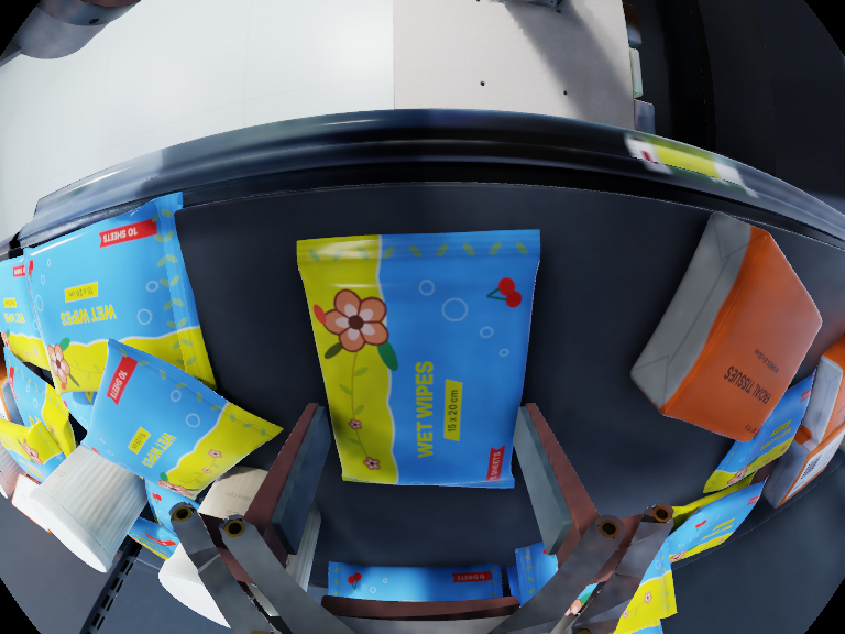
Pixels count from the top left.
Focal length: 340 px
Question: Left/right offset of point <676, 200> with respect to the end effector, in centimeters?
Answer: right: 11.7 cm

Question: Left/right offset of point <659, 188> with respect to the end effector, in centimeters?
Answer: right: 10.6 cm

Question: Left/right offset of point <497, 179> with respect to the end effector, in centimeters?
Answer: right: 2.9 cm

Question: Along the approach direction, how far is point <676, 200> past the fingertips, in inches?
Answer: 0.3 in

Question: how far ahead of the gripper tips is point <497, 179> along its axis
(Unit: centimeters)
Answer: 0.7 cm

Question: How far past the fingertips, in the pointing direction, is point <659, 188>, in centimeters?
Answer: 0.7 cm

